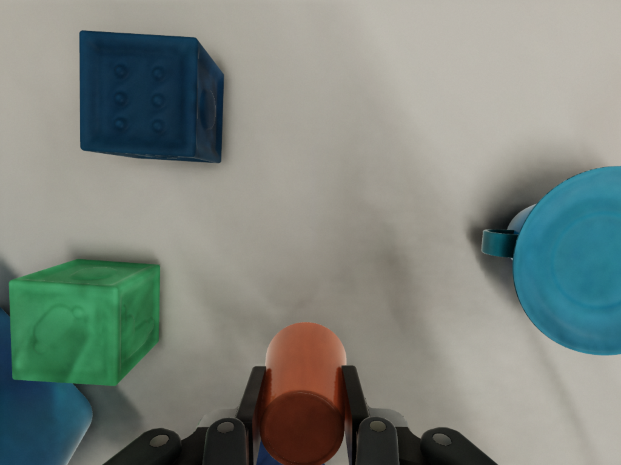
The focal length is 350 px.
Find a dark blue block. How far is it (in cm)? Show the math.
Pixel: (163, 122)
Opposite edges: (79, 92), (223, 101)
Size in the image = √((223 - 79)² + (101 - 92)²) = 144 px
True size ≈ 7.3 cm
Distance from the camera = focal length × true size / size in the image = 350 × 7.3 / 144 = 17.7 cm
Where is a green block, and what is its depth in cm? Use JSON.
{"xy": [79, 325], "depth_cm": 17.9}
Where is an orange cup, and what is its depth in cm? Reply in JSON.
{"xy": [312, 425], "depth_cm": 12.6}
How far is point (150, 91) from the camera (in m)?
0.165
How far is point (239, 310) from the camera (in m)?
0.233
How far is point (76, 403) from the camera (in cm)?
22.8
